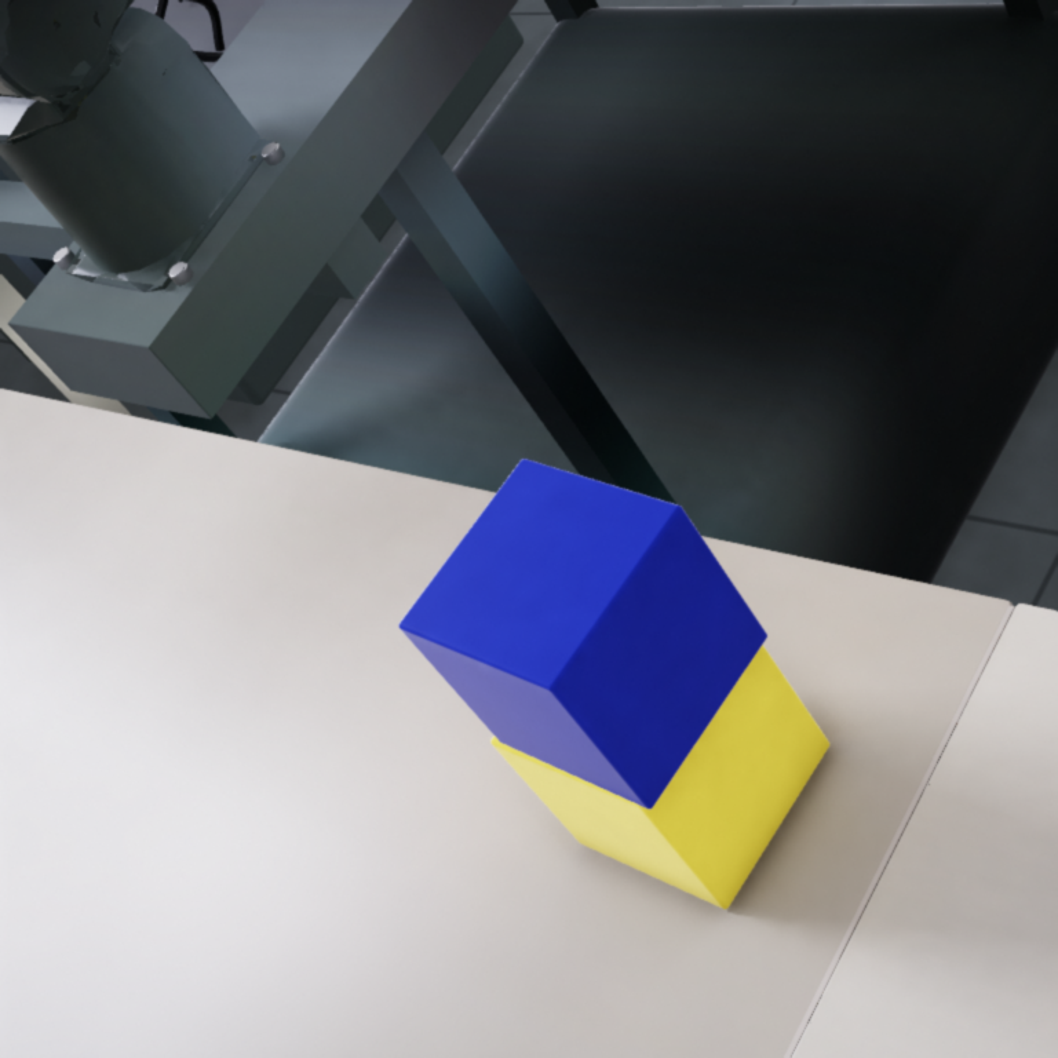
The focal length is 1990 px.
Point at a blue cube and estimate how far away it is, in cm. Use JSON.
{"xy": [623, 682], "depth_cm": 51.0}
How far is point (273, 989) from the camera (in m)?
0.637
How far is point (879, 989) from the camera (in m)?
0.536
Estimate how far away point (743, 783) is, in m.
0.565
